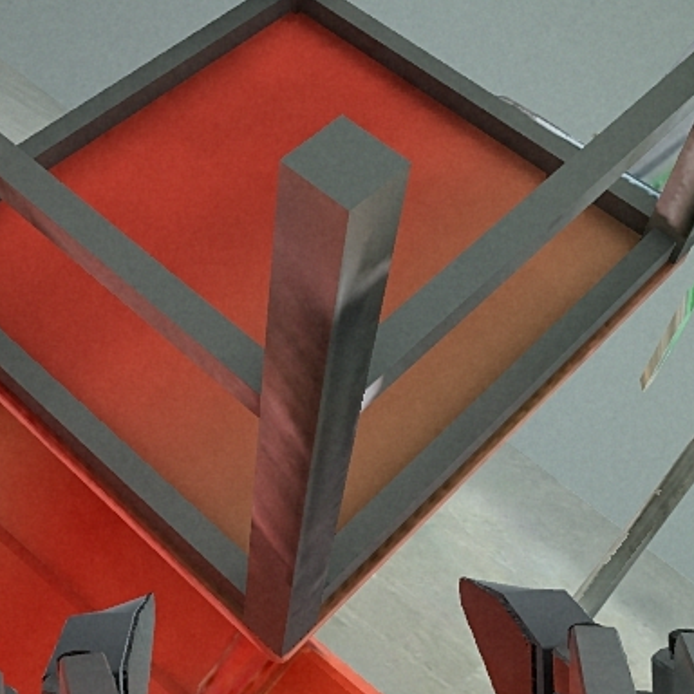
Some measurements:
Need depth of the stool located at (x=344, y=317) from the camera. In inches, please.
It's roughly 14.5 inches from the lens.

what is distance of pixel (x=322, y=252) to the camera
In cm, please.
Approximately 34.3 centimeters.

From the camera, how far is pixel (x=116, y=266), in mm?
468 millimeters, roughly.

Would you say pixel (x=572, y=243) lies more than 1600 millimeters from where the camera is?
No

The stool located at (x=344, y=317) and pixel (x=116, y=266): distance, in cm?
13.6 centimeters or so.

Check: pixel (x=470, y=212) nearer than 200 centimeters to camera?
Yes

